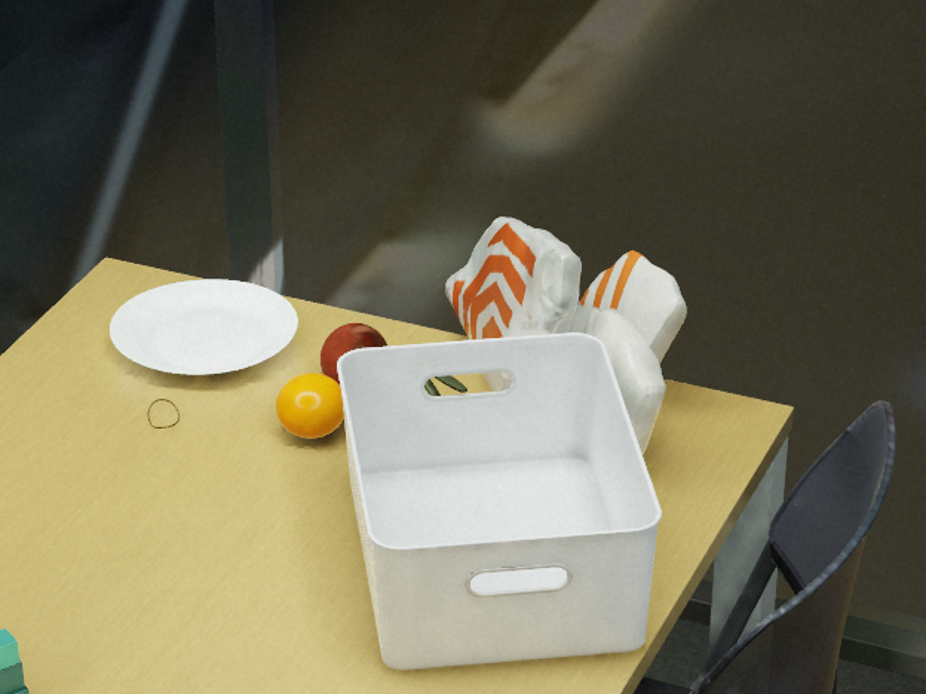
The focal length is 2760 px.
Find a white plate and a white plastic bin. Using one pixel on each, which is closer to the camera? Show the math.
White plate: at (169, 326), depth ≈ 337.8 cm
White plastic bin: at (505, 498), depth ≈ 305.7 cm
Compare the depths: 305.7 < 337.8
Answer: white plastic bin
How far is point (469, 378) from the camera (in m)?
3.269
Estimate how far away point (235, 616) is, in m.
2.896
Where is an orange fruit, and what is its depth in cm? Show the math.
Location: (322, 404)
Edge pixels: (306, 373), (312, 438)
Apparent size = √((312 - 306)² + (438 - 373)²) = 65 px
Actual size ≈ 7.5 cm
Depth = focal length × actual size / apparent size = 2760 × 7.5 / 65 = 318.5 cm
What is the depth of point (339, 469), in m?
3.118
